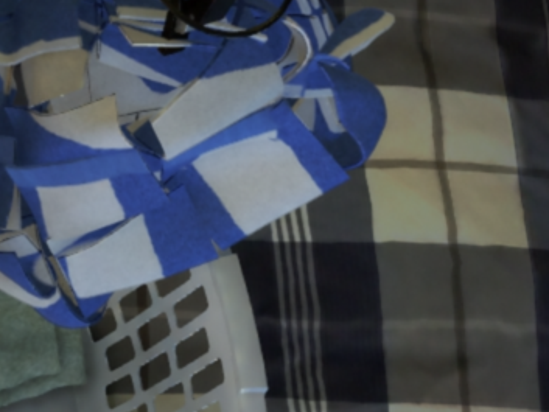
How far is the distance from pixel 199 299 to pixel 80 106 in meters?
0.665

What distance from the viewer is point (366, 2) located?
3369mm

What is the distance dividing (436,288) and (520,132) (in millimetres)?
192

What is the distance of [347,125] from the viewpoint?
2662mm

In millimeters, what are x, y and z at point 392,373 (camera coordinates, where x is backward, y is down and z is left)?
(-3259, 158, -112)

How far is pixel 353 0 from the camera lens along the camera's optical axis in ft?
11.044

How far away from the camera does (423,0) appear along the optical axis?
11.115 feet

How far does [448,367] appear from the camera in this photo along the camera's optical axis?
10.765ft

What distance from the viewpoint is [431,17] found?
3386 mm

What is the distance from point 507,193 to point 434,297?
0.136m

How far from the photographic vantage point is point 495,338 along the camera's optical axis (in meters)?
3.301

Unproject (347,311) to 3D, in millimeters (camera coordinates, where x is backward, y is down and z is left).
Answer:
(-3263, 100, -69)

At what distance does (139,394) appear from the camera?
3092 millimetres

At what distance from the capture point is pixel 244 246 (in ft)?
10.688

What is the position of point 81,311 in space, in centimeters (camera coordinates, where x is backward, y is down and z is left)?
(-270.0, 8.3, 15.1)
